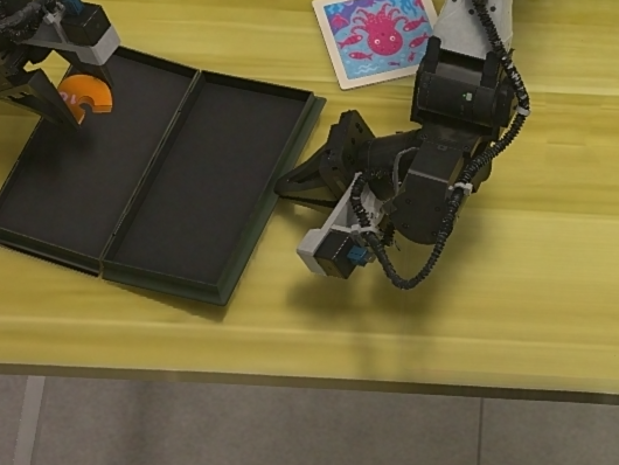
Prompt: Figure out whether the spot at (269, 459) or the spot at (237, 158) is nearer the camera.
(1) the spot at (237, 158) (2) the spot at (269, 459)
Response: 1

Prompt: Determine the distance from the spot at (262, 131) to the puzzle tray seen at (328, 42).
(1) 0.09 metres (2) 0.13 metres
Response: 2

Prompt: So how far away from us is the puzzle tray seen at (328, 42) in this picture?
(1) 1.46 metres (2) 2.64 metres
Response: 2

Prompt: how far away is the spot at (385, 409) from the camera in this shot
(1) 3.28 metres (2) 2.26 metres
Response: 1

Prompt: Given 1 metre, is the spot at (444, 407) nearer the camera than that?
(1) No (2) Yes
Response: 1

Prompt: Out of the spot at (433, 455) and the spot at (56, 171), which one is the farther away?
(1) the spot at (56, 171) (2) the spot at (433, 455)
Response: 2

